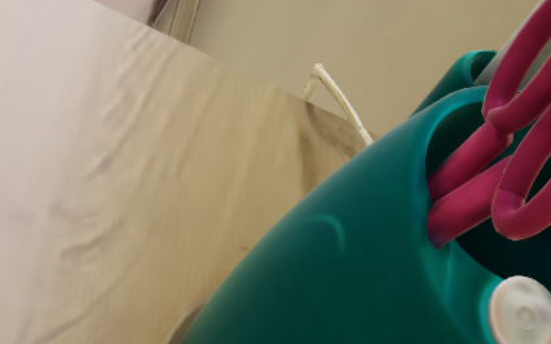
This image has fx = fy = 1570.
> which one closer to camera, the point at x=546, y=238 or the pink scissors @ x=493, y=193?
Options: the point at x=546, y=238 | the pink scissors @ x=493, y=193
the pink scissors @ x=493, y=193
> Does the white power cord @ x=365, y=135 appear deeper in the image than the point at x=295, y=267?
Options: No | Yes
Yes
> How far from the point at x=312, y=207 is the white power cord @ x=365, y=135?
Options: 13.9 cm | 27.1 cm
13.9 cm
